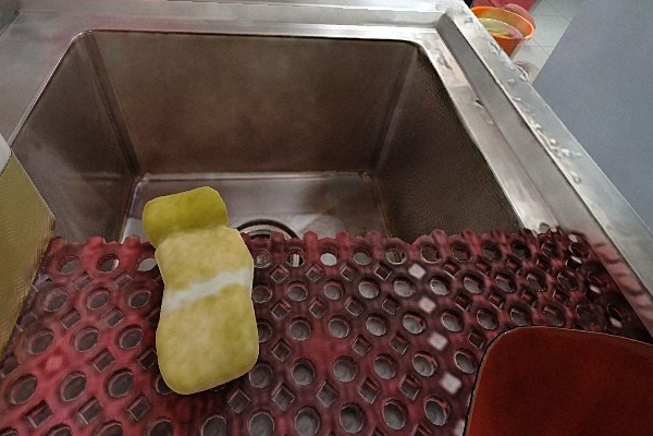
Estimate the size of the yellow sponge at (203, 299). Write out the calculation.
Physical span ≈ 10.6 cm
Edge pixels: (192, 189), (213, 386)
Span in the image = √((213 − 192)² + (386 − 189)²) = 198 px
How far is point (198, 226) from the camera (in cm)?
22.5
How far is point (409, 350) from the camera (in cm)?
22.1
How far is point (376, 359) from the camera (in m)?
0.22
